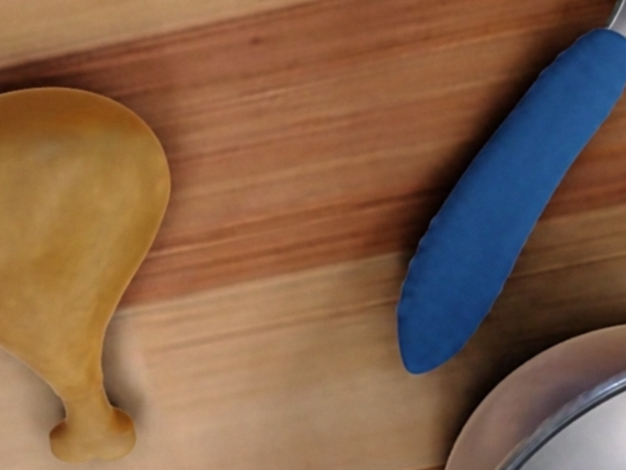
(1) Need depth of the drumstick @ (46,170) from the camera.
Solution: around 132 millimeters
(2) From where this photo was taken, how far away is the spoon @ (523,169)?
Solution: around 173 millimeters
(3) The spot at (526,189) from the spoon @ (523,169), distance?
Solution: around 5 millimeters
